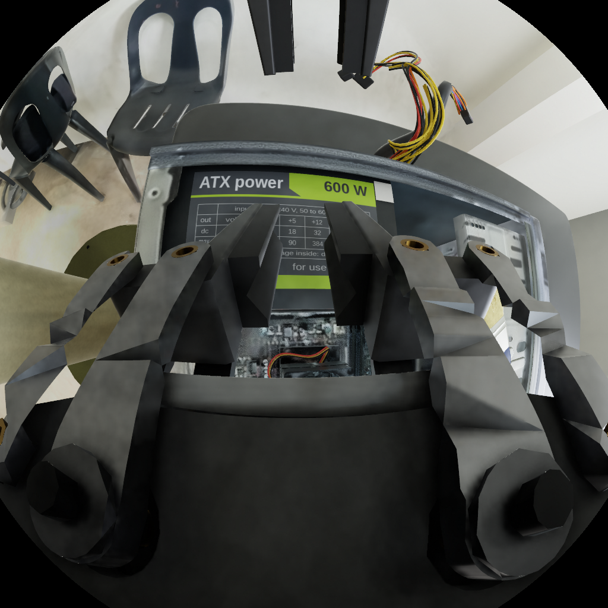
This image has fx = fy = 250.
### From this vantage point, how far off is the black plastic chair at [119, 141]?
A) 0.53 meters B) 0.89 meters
A

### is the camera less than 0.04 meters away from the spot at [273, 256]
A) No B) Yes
A

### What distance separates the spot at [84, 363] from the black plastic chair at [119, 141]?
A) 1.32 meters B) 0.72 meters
B

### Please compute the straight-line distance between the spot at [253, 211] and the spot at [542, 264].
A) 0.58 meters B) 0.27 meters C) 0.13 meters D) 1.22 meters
B

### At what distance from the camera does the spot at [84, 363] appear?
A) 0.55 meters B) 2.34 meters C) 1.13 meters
A

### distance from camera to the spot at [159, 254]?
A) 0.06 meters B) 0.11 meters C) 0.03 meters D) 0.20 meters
B

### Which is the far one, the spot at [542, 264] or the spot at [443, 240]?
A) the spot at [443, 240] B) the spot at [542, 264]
A

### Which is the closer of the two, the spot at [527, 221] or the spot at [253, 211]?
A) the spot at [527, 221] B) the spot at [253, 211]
B

